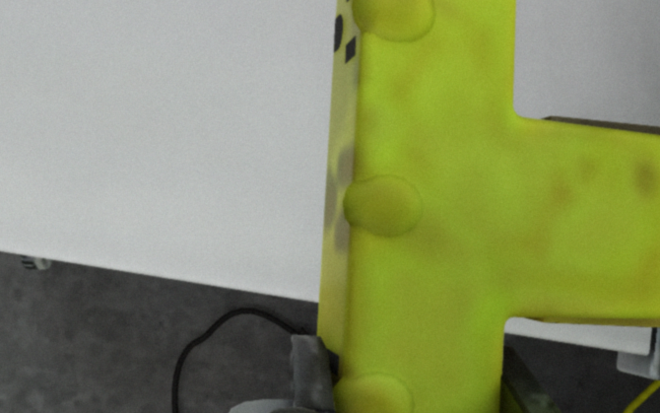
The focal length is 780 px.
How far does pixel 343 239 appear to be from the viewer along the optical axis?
0.501ft

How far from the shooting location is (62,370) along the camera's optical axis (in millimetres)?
1014

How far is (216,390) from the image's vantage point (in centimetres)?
103.4

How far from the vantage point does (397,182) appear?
14.8cm

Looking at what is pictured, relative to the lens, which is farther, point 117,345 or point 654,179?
point 117,345

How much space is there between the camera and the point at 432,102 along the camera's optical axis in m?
0.151

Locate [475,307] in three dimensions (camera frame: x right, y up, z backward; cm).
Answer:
(2.8, -1.9, -15.2)

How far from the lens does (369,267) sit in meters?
0.147

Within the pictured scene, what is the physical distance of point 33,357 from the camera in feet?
3.320

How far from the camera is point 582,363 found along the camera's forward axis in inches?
42.89

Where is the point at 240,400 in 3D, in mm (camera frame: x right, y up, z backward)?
(-119, -259, -1036)

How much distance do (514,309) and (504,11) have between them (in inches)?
2.30

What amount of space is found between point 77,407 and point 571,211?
38.30 inches

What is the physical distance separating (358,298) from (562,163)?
0.050 m

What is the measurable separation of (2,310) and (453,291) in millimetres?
986

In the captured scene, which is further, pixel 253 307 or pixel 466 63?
pixel 253 307

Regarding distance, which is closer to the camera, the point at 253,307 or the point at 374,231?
the point at 374,231
